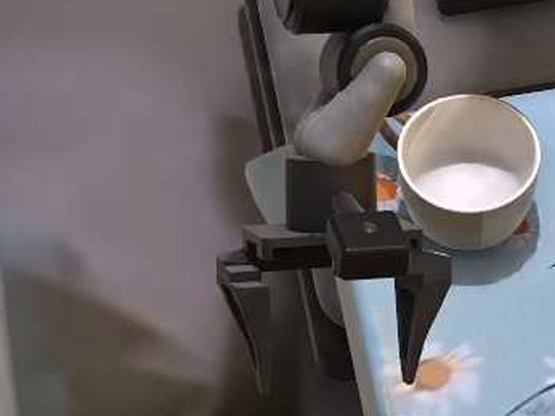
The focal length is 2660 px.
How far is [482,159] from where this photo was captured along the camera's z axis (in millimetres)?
1983

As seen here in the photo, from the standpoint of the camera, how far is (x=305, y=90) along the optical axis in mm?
2420

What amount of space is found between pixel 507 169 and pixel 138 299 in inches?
25.18

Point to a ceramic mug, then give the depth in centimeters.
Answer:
[485, 158], 198.3 centimeters

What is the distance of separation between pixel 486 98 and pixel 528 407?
230 mm

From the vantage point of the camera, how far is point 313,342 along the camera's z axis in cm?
240.2

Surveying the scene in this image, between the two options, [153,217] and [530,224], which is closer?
[530,224]

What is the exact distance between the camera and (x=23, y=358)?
2497 mm

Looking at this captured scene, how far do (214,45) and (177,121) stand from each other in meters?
0.098

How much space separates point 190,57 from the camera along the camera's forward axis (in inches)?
105.46

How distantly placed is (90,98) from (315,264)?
3.374ft

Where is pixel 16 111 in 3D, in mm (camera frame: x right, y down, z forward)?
(-259, -96, 2651)

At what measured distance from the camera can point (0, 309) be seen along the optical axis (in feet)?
7.960

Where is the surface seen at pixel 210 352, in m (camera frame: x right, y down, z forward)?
(-0.062, 0.135, 2.492)

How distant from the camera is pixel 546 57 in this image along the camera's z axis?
7.953 ft

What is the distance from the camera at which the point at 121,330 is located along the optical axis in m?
2.509

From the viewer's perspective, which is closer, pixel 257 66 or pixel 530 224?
pixel 530 224
